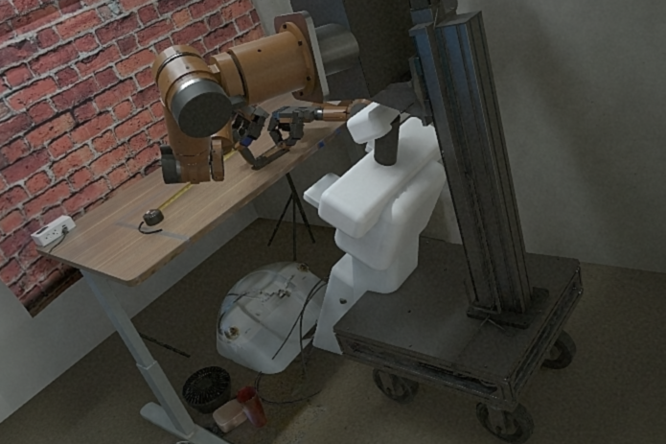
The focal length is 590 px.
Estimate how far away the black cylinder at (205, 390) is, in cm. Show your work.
Real size ≈ 20.2 cm
Endpoints: (187, 404), (228, 374)
Apparent size = √((228 - 187)² + (404 - 374)²) = 51 px
Depth = focal length · real size / apparent size = 590 · 20.2 / 51 = 233.7 cm
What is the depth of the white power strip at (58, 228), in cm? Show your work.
Real size ≈ 14.6 cm
Endpoints: (39, 245), (71, 219)
Apparent size = √((71 - 39)² + (245 - 219)²) = 41 px
Depth = focal length · real size / apparent size = 590 · 14.6 / 41 = 210.1 cm
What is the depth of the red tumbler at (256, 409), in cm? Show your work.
Real size ≈ 16.2 cm
Endpoints: (242, 388), (265, 423)
Apparent size = √((265 - 242)² + (423 - 388)²) = 42 px
Depth = focal length · real size / apparent size = 590 · 16.2 / 42 = 227.6 cm
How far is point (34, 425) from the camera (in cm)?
272.4
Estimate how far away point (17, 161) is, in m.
2.10
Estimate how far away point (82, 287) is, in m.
3.06
